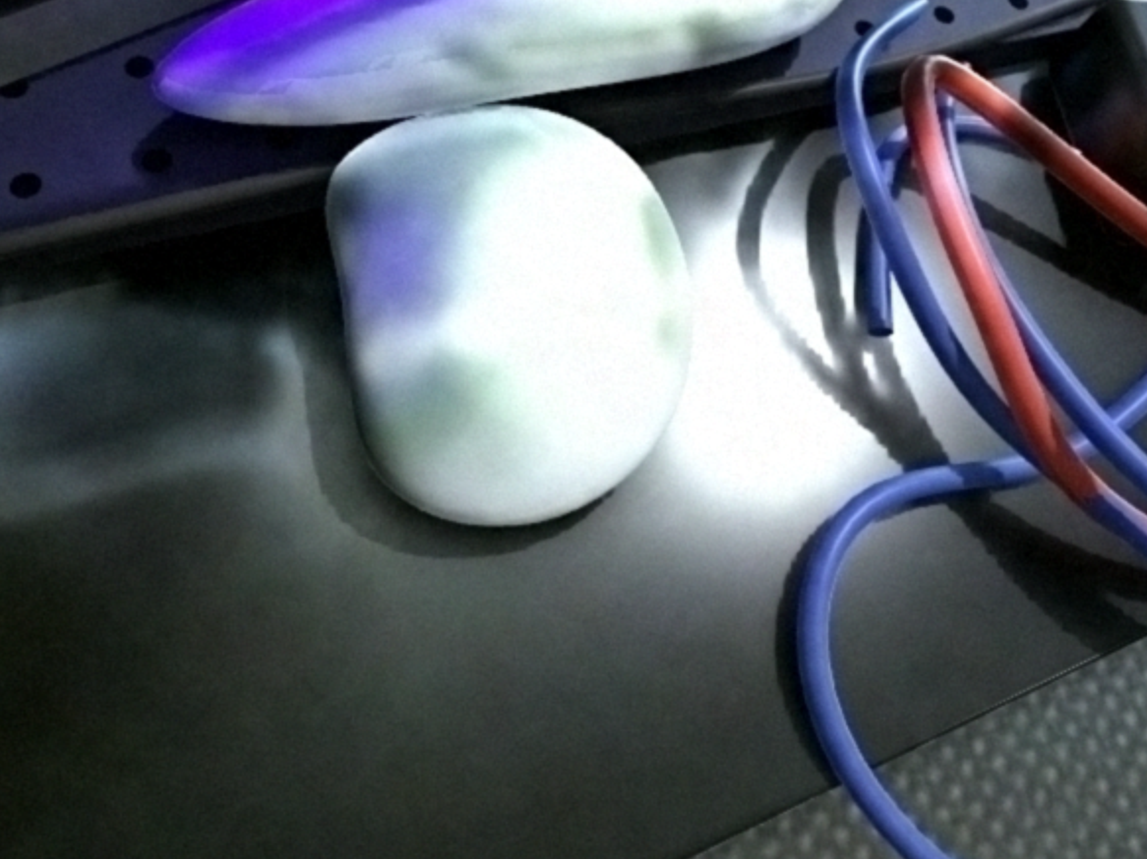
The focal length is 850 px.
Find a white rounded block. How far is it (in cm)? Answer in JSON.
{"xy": [504, 358], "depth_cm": 15.9}
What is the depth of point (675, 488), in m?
0.182
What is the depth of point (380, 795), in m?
0.152
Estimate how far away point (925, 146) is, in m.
0.184
